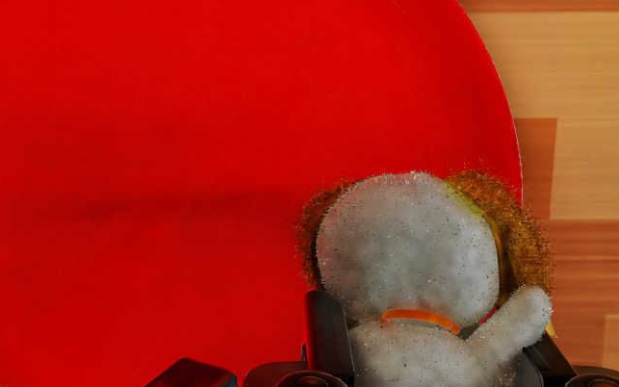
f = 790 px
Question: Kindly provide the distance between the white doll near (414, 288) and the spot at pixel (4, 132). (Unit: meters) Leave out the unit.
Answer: 0.133

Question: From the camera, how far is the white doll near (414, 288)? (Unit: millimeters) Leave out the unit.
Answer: 142

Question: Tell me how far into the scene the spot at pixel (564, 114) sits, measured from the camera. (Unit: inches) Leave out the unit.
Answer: 8.8

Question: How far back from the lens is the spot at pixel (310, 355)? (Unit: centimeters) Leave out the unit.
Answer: 13.7

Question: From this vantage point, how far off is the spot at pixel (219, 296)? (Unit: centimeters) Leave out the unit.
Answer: 23.2

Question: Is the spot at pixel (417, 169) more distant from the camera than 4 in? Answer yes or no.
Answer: Yes.

